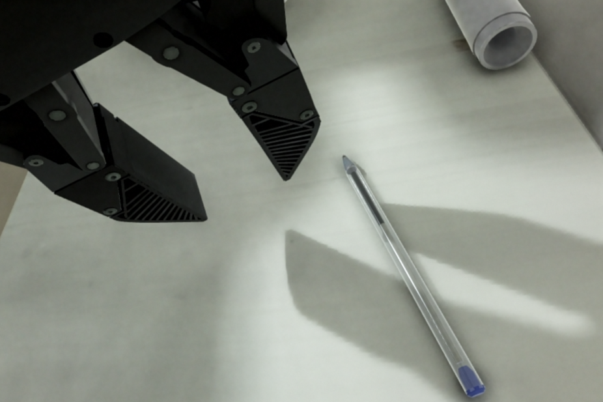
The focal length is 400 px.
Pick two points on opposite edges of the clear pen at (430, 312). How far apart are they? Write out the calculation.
Actual span ≈ 13.4 cm
Endpoints: (342, 160), (478, 395)
Span in the image = √((478 - 342)² + (395 - 160)²) = 272 px
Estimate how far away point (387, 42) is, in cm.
30.7
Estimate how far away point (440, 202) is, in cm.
21.8
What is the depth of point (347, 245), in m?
0.215
